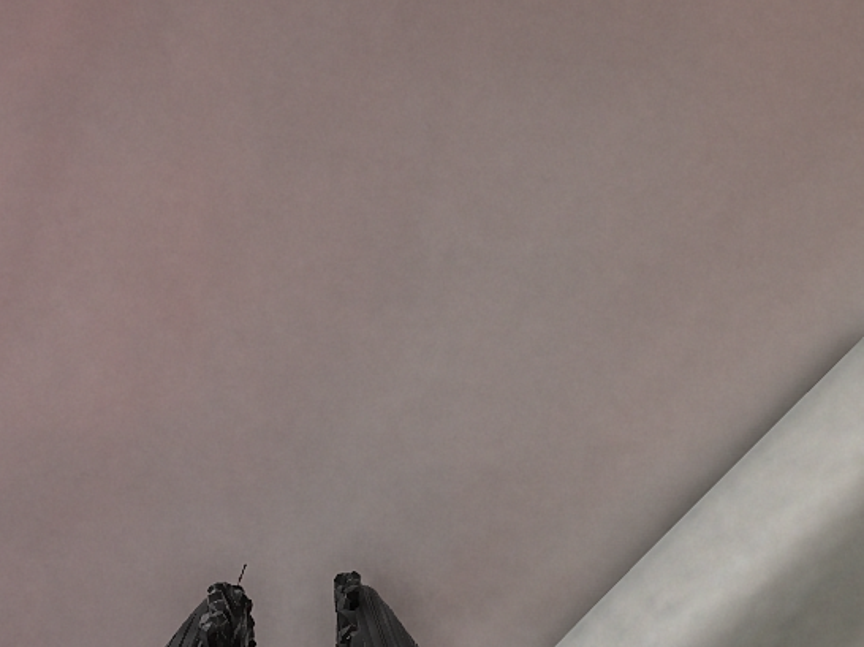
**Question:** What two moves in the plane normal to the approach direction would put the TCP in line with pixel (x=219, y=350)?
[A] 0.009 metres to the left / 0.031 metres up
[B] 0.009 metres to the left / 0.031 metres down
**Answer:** A

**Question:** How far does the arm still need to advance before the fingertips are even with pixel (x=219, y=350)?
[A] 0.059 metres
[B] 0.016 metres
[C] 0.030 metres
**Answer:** B

